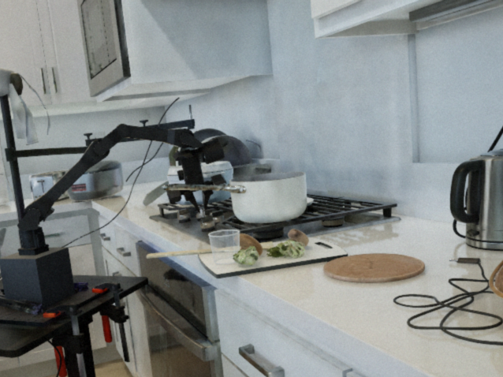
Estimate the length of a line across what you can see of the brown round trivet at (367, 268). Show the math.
Real span ≈ 18.3 cm
Opposite edges: (323, 268), (424, 268)
Span in the image = 424 − 323 = 101 px
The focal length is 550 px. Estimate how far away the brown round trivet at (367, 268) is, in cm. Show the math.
Distance from the camera = focal length × real span / span in the image = 550 × 18.3 / 101 = 99.7 cm
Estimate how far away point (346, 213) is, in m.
1.440
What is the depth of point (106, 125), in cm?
353.6
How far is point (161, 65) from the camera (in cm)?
198.7
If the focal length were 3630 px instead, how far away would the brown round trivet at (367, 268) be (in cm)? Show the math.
Distance from the camera = focal length × real span / span in the image = 3630 × 18.3 / 101 = 657.7 cm
